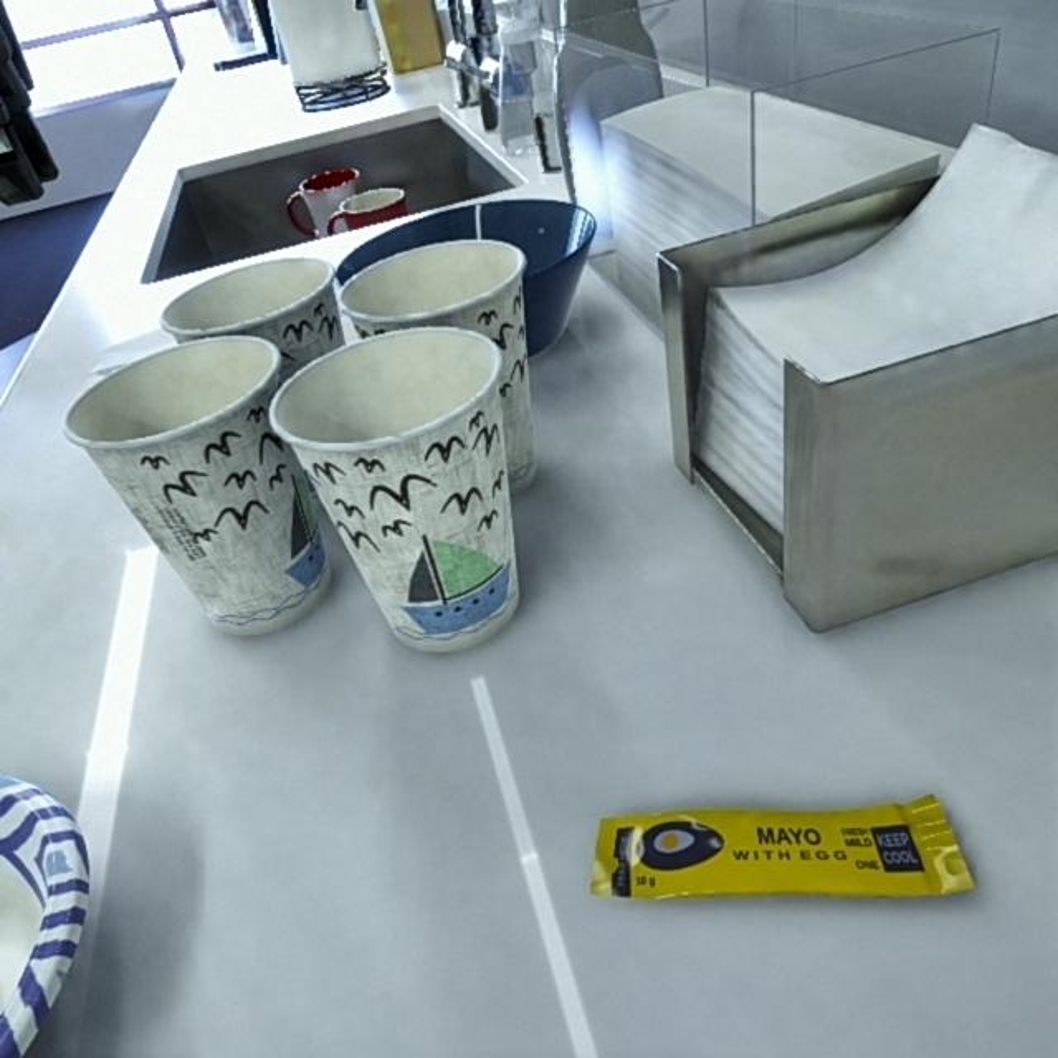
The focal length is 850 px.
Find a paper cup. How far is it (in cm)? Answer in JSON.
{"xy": [420, 424], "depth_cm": 36.8}
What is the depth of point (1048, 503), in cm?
32.2
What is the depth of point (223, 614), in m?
0.381
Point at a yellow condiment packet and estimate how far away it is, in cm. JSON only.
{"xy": [923, 835], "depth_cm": 25.4}
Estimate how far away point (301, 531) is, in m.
0.376
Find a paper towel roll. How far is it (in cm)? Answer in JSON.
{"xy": [326, 35], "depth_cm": 138.9}
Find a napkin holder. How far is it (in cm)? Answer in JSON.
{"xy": [913, 440], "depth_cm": 28.6}
